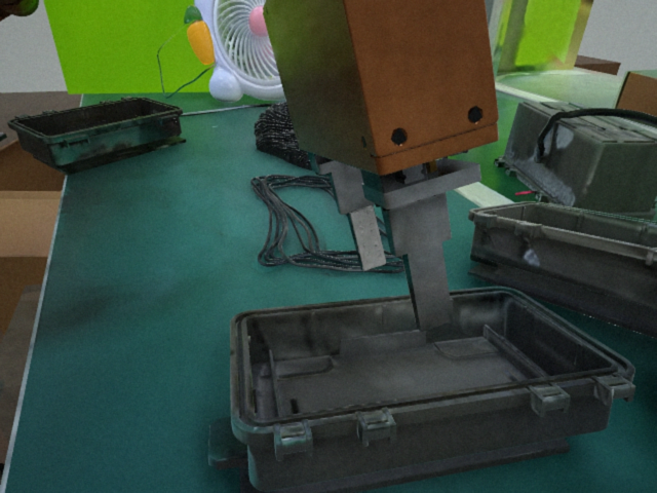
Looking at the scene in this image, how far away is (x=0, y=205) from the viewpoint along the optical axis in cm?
82.1

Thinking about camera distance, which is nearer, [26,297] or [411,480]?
[411,480]

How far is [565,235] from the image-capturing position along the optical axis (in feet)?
0.866

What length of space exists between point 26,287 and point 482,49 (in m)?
0.973

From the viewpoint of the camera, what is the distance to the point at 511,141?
0.556 m

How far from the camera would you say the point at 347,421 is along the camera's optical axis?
0.161 meters

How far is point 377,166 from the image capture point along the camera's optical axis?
0.139 m

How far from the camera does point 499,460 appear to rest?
20.9 centimetres

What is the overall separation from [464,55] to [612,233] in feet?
0.853

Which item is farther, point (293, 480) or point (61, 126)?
point (61, 126)

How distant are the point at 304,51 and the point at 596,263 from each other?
205mm

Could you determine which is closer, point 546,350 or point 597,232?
point 546,350

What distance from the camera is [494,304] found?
27.2 cm

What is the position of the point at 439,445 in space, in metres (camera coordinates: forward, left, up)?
(0.181, -0.046, -0.082)

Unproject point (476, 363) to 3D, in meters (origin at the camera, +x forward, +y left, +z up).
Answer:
(0.250, -0.085, -0.067)

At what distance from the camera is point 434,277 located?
0.189 meters

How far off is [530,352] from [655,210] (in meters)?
0.344
